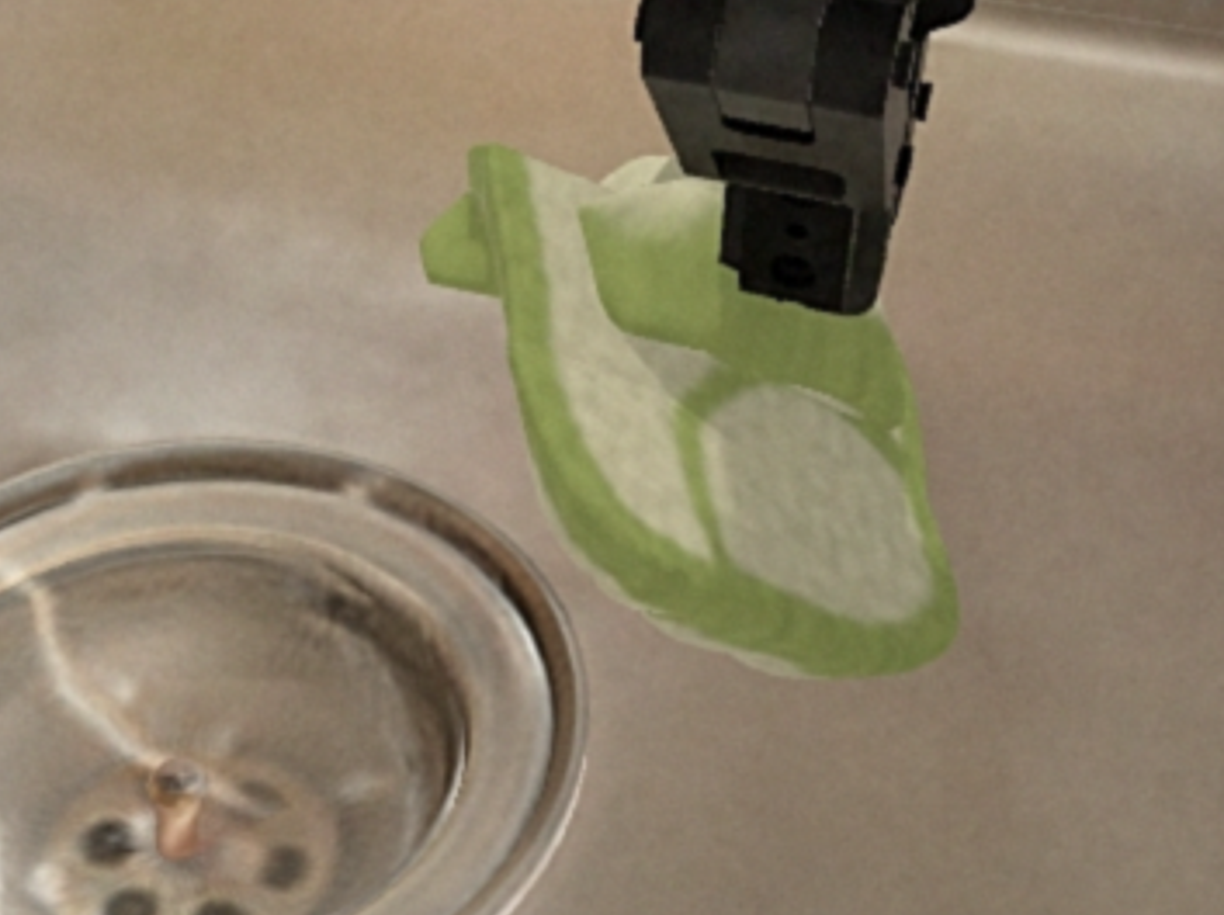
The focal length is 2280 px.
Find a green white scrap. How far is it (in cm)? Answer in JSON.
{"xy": [809, 490], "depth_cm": 32.0}
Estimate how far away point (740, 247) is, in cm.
31.6
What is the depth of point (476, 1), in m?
0.460
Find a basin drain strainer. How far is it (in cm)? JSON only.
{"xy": [282, 705], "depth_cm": 36.5}
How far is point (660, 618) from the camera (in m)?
0.305
